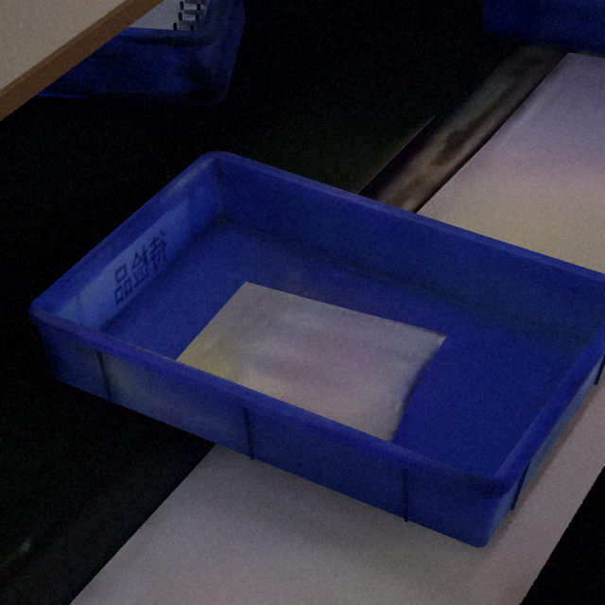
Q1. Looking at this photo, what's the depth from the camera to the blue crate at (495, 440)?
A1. Approx. 1.36 m.

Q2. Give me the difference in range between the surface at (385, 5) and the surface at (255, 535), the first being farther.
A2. Approx. 0.70 m.

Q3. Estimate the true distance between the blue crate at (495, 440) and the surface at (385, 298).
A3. Approx. 0.21 m.

